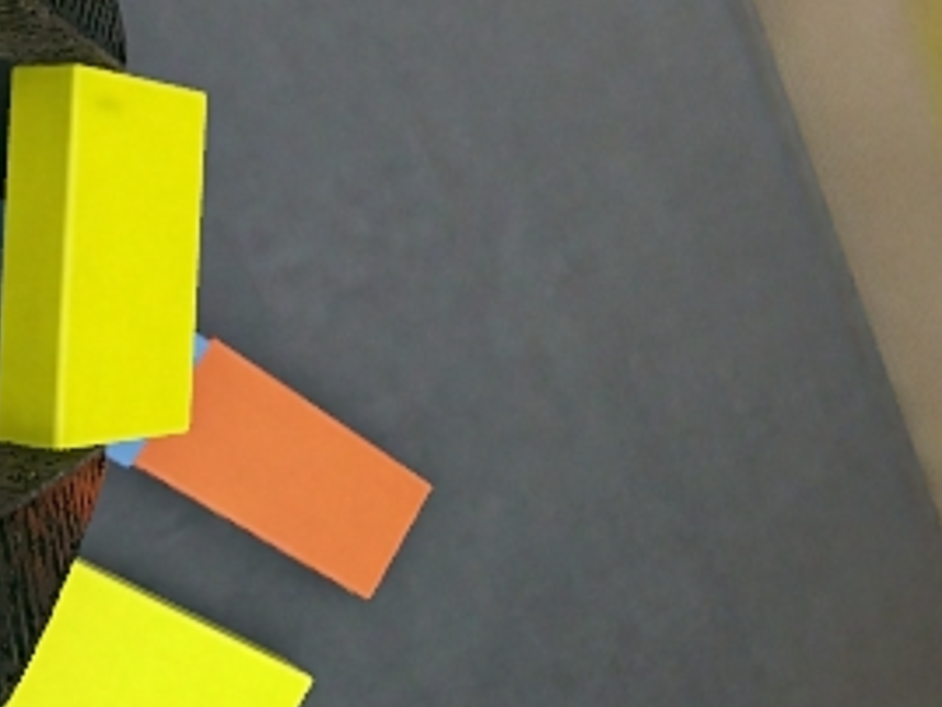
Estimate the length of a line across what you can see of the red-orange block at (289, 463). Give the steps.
Physical span ≈ 2.8 cm
Opposite edges: (250, 531), (320, 410)
Span in pixels = √((320 - 250)² + (531 - 410)²) = 140 px
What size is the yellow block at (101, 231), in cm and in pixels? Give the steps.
Physical span ≈ 5.7 cm
Opposite edges: (91, 443), (109, 70)
Span in pixels = √((109 - 91)² + (443 - 70)²) = 373 px
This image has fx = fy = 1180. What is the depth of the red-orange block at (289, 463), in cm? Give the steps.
Depth = focal length × physical span / span in pixels = 1180 × 2.8 / 140 = 23.6 cm
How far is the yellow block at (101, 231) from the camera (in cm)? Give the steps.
Depth = focal length × physical span / span in pixels = 1180 × 5.7 / 373 = 18.0 cm
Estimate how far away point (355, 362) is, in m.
0.267
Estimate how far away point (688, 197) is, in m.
0.328
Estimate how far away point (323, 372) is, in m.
0.262
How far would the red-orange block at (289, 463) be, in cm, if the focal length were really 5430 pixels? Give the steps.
Depth = focal length × physical span / span in pixels = 5430 × 2.8 / 140 = 108.6 cm
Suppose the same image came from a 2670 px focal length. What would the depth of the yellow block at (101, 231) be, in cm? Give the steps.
Depth = focal length × physical span / span in pixels = 2670 × 5.7 / 373 = 40.8 cm
